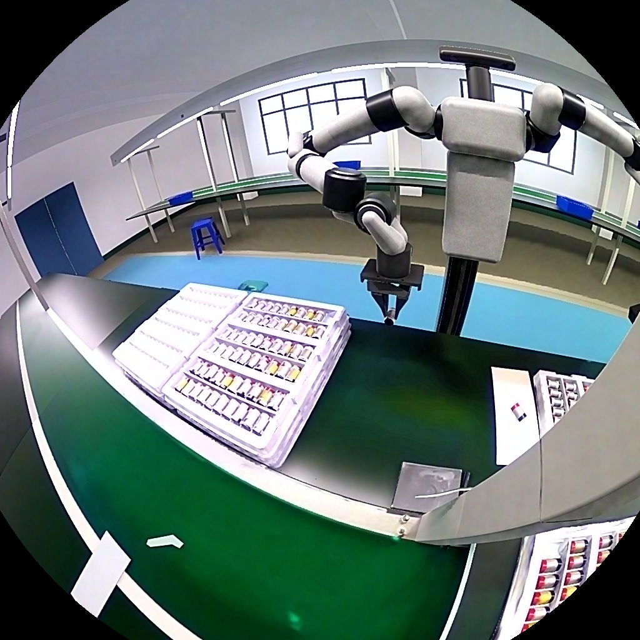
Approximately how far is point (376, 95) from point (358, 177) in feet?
0.826

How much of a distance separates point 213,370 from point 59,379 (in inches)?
30.64

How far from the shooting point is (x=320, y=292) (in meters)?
2.077

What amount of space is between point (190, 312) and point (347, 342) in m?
0.414

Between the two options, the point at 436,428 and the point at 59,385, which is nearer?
the point at 436,428

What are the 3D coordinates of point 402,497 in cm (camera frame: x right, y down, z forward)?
(12.1, 25.8, 29.9)

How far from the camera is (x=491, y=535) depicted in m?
0.093

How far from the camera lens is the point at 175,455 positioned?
0.392 meters

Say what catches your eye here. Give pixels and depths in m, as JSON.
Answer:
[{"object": "grey metal post", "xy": [520, 485], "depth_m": 0.084}]

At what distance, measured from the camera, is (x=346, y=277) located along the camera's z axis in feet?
7.246

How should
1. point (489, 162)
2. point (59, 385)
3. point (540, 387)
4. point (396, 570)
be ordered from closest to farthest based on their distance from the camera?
point (396, 570) < point (540, 387) < point (489, 162) < point (59, 385)

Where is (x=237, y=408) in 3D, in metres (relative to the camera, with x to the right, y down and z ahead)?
(-0.139, 0.150, 0.402)

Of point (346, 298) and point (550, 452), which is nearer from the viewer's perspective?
point (550, 452)

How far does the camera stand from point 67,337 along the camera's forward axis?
781 mm

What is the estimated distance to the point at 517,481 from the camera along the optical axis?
89mm

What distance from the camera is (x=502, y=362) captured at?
45.9cm

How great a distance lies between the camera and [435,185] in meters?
1.823

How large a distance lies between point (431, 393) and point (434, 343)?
0.445ft
